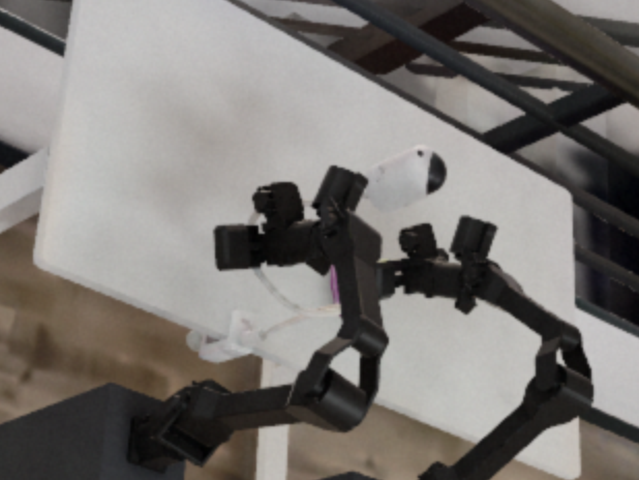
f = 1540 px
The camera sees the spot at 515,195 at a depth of 10 ft.
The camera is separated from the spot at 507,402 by 9 ft.
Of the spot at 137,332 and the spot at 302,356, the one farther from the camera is the spot at 137,332.
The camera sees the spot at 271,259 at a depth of 7 ft.
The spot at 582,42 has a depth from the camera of 10 ft.
